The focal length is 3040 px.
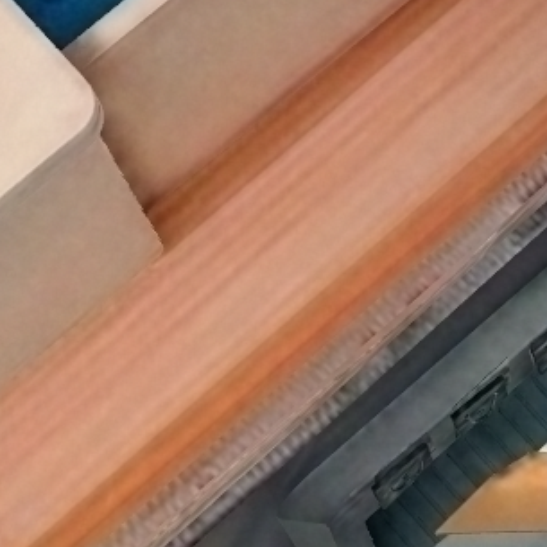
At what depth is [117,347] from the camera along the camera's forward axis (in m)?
0.68

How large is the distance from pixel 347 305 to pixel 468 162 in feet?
0.14

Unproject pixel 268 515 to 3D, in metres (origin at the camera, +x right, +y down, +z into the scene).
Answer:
(-0.001, 0.063, 0.794)

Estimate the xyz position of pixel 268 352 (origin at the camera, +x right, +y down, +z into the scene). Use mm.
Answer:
(-1, 18, 678)

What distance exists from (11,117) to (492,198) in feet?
0.44

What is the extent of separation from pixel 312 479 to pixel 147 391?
0.396ft

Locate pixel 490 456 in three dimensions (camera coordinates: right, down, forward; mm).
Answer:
(67, 57, 937)

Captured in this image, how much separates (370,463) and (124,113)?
179 mm

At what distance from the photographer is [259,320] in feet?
2.23

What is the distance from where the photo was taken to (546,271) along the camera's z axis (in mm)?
797

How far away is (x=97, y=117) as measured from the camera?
595 mm

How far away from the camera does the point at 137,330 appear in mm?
684

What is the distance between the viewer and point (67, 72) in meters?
0.59

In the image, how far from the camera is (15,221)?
24.23 inches

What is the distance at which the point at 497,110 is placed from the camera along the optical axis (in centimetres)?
68.7

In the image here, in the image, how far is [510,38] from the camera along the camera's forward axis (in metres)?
0.69
